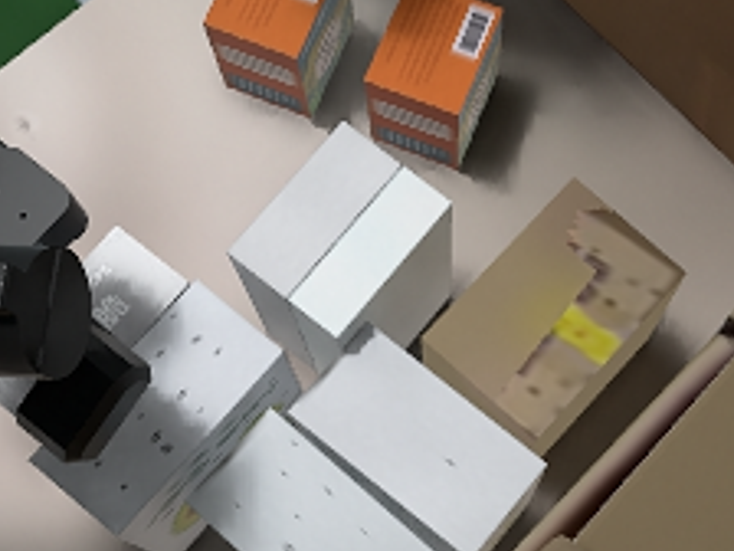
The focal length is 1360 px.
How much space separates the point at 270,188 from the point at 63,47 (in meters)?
0.186

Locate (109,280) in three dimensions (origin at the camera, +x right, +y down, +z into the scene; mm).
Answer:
(-148, 3, 812)

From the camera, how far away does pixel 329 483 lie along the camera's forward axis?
75.7 cm

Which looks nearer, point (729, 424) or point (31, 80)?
point (729, 424)

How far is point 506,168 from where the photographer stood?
3.216 ft

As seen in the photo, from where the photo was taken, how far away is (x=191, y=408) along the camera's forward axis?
774mm

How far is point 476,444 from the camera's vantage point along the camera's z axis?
0.756 meters

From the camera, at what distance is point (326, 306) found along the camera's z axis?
0.760 m

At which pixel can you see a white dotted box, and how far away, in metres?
(355, 546), 0.746 metres

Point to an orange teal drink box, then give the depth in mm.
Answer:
(303,24), 911 mm

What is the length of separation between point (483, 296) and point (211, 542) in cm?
26.9

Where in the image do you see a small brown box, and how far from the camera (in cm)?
(532, 368), 77.5 cm

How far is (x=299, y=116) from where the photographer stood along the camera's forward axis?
1000mm

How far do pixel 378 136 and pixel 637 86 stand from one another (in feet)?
0.640

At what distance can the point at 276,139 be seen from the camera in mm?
996

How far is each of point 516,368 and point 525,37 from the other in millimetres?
330

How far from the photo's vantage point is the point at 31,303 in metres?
0.578

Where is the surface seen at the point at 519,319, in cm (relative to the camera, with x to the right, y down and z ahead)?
(8.8, 2.6, 78.4)

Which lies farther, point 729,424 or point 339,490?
point 339,490
